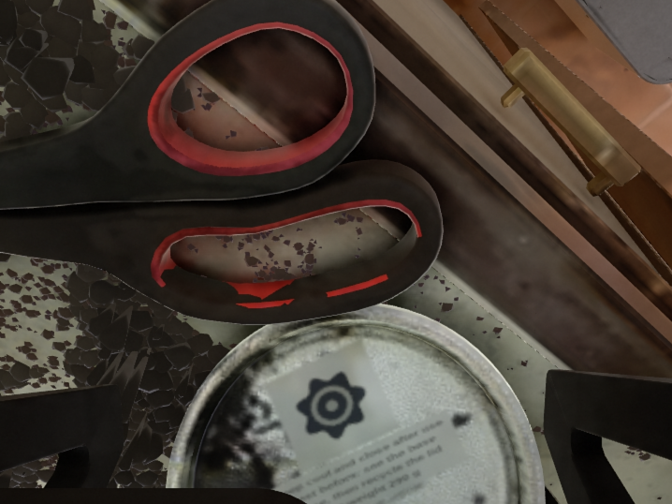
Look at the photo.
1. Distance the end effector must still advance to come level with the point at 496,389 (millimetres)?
approximately 20 mm
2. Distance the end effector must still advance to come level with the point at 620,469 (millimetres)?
approximately 57 mm
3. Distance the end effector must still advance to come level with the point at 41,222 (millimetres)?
approximately 12 mm
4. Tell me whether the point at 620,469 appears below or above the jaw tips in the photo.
below
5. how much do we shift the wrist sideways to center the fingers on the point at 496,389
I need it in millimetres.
39 mm right
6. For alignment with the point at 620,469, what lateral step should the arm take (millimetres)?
91 mm right
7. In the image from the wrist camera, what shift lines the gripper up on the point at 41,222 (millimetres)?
64 mm left, 37 mm up
